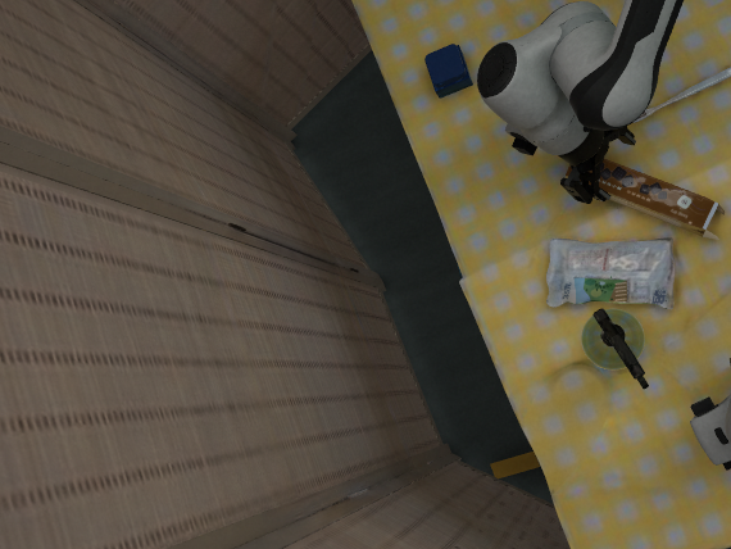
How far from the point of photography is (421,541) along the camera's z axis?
49.17 inches

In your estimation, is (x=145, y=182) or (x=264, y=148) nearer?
(x=145, y=182)

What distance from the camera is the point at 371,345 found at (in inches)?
71.60

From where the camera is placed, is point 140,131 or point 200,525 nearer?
point 200,525

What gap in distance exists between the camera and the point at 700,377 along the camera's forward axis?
1210 mm

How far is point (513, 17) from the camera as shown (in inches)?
54.27

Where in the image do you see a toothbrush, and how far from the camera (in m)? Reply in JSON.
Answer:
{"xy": [695, 87], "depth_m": 1.260}

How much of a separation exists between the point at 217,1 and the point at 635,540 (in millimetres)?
1334

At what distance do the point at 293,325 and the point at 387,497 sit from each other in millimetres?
359

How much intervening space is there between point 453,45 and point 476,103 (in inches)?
4.19

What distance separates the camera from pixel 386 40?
57.04 inches

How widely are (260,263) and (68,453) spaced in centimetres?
69.4

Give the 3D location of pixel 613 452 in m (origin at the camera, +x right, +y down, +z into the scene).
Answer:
(0.398, 0.285, 1.236)

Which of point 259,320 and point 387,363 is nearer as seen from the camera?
point 259,320

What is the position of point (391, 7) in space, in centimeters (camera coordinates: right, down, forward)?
(4.9, -49.2, 145.4)

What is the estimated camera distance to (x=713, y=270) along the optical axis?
4.015 feet

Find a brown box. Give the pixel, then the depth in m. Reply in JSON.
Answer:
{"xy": [664, 203], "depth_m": 1.210}

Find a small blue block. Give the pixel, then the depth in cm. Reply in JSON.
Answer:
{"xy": [445, 81], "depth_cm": 134.7}

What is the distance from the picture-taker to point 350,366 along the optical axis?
1.62m

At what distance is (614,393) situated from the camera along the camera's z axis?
1.25m
